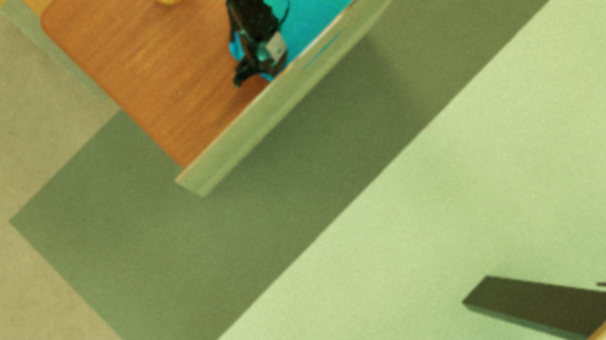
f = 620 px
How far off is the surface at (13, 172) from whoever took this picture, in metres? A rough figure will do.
1.5
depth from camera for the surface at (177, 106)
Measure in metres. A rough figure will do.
0.9
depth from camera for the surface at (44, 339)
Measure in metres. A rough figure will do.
1.5
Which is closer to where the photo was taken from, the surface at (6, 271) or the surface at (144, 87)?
surface at (144, 87)
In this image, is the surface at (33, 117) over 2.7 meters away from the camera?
No.
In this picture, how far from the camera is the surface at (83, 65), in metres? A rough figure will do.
0.9
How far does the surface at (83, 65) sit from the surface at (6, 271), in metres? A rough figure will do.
0.9
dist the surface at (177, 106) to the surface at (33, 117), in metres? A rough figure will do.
0.9
